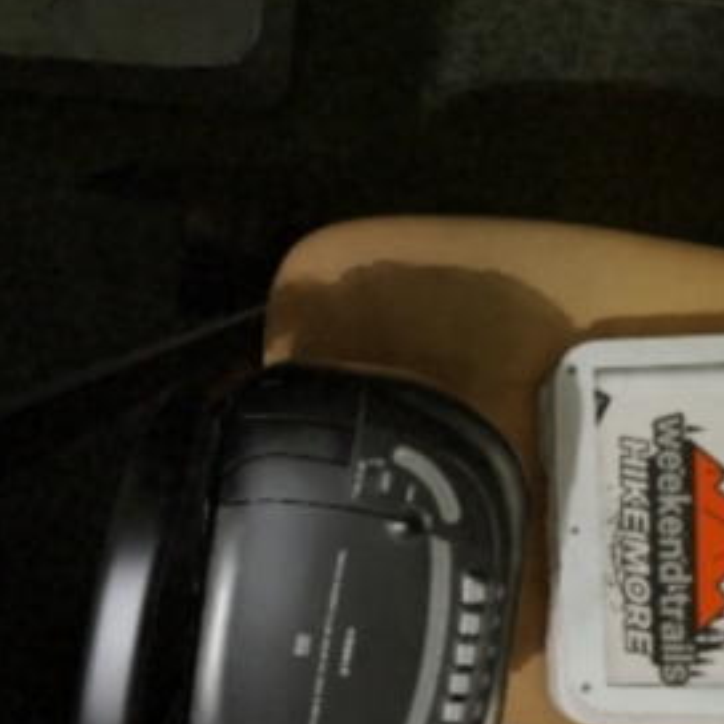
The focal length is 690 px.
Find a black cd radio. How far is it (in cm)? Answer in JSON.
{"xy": [392, 594], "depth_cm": 35.9}
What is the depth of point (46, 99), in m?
0.94
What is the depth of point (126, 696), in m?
0.32
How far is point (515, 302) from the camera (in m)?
0.50
